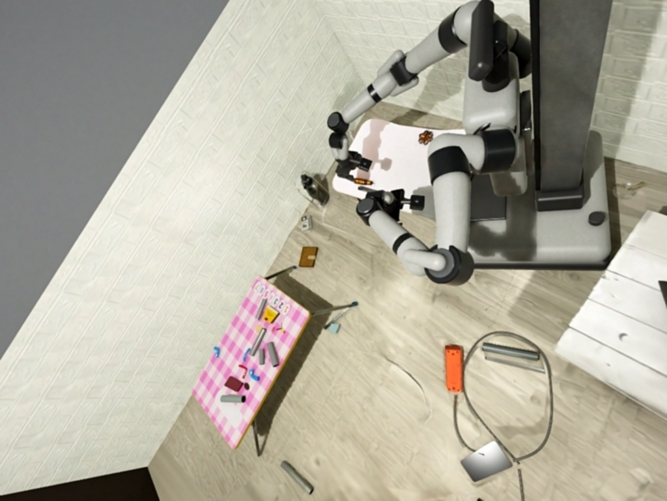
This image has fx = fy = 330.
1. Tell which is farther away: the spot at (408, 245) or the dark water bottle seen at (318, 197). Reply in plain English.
The dark water bottle seen at (318, 197) is the farther one.
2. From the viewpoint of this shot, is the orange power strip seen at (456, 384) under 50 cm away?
No.
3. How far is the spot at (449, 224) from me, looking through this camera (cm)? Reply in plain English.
70 cm.
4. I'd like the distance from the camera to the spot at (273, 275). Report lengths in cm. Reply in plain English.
About 169 cm from the camera.
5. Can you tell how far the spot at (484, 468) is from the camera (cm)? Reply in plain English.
114 cm, roughly.
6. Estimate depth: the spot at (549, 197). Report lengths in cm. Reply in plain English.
Approximately 106 cm.
